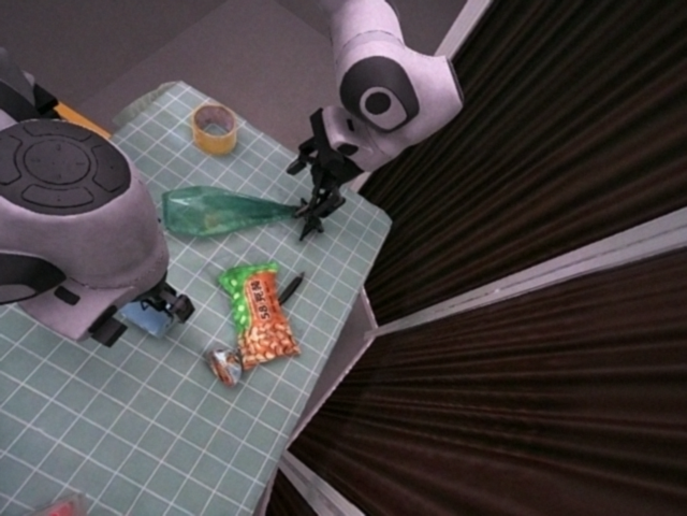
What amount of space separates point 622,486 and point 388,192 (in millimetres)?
958

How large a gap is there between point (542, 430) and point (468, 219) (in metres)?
0.547

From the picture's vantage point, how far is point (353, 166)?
0.549m

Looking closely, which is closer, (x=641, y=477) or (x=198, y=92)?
(x=641, y=477)

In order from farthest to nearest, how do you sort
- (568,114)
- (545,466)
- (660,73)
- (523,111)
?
(523,111), (568,114), (660,73), (545,466)

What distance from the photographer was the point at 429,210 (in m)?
0.983

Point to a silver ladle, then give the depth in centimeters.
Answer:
(229, 367), 55.0 centimeters

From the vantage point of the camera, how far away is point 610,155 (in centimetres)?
56.3

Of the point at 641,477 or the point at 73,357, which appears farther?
the point at 73,357

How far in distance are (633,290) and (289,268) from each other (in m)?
0.576

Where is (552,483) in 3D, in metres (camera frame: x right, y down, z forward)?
(0.215, 0.231, 0.352)

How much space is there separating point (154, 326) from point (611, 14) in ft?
2.805

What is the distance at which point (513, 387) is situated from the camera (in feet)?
1.700

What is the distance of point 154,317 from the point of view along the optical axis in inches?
21.43

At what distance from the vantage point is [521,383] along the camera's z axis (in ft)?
1.680

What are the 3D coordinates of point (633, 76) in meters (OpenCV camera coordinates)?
(0.436, -0.271, 0.513)

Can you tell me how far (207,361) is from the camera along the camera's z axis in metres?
0.607

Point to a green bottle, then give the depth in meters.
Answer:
(200, 203), 0.599 meters

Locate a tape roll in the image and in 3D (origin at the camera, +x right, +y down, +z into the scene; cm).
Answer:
(199, 116), at (-30.9, -30.2, 73.2)

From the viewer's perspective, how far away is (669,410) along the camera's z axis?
0.324m
